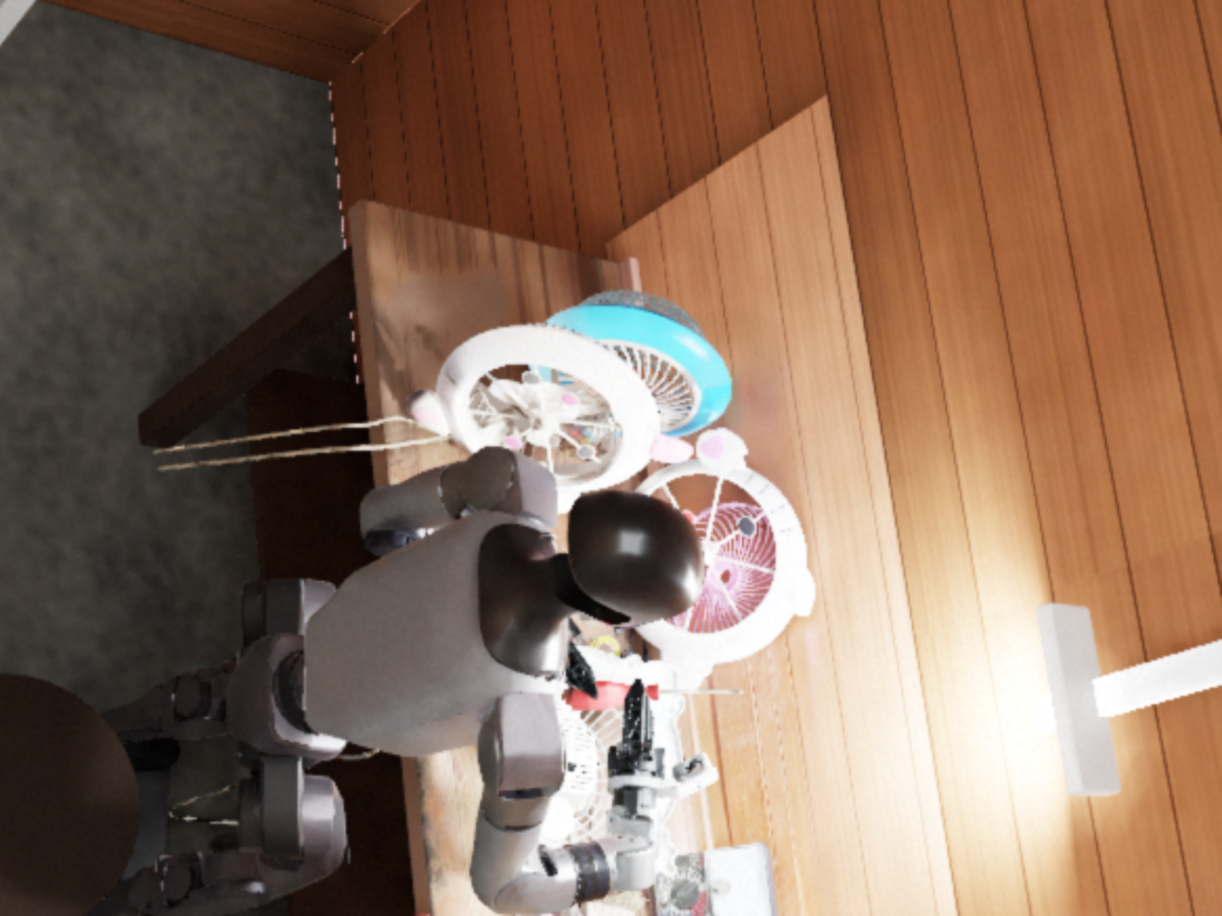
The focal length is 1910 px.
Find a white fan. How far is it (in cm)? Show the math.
Position in the image: (483, 422)
Edges: (457, 349), (641, 468)
Span in the image = sqrt((641 - 457)^2 + (468 - 349)^2) = 219 px
Real span: about 26.6 cm
Distance from the camera = focal length * real span / span in the image = 1910 * 26.6 / 219 = 232.0 cm
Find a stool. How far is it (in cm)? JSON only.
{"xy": [42, 805], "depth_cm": 218.5}
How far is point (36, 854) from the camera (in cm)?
216.6
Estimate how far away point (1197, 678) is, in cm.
188.8
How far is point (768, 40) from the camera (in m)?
2.440
